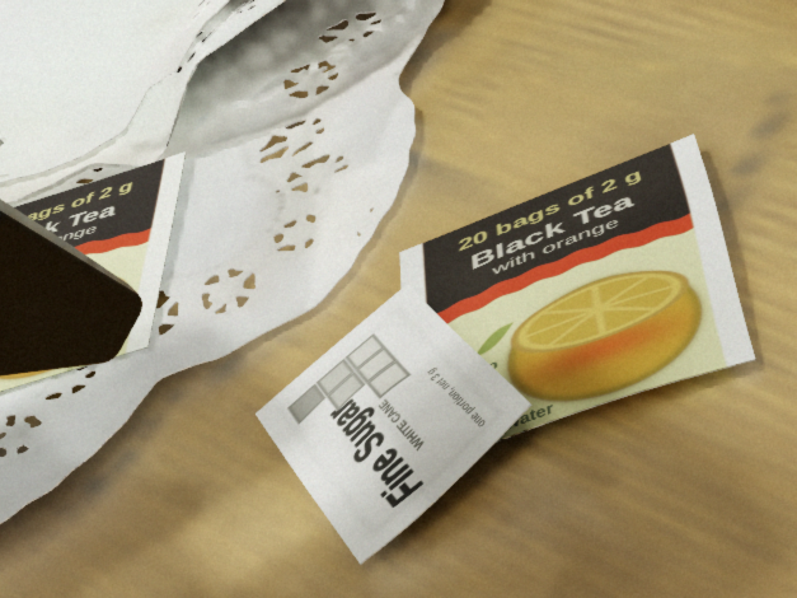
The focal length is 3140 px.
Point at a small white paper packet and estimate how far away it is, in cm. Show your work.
Location: (359, 429)
Opposite edges: (307, 490), (472, 348)
Size in pixels = √((472 - 307)² + (490 - 348)²) = 218 px
Real size ≈ 3.6 cm
Depth = focal length × real size / size in pixels = 3140 × 3.6 / 218 = 51.9 cm
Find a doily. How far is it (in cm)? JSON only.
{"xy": [126, 149], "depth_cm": 63.0}
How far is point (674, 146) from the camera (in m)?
0.548
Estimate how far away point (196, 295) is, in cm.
58.0
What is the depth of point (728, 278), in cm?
51.3
